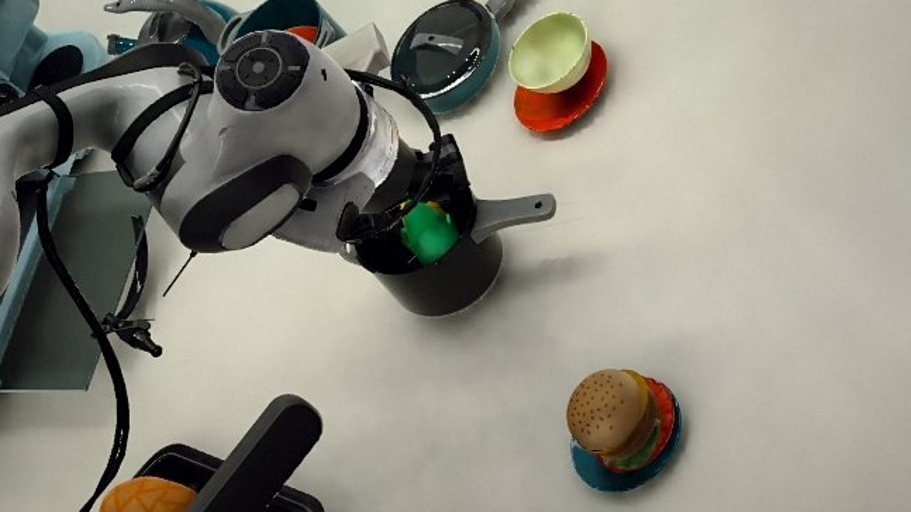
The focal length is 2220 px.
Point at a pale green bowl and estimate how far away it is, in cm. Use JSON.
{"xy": [542, 56], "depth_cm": 203.7}
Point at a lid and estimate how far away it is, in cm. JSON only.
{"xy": [444, 62], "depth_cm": 208.0}
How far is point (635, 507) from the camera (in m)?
1.733
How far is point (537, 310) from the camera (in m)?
1.899
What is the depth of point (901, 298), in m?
1.700
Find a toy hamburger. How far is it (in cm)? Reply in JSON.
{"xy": [611, 402], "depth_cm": 171.3}
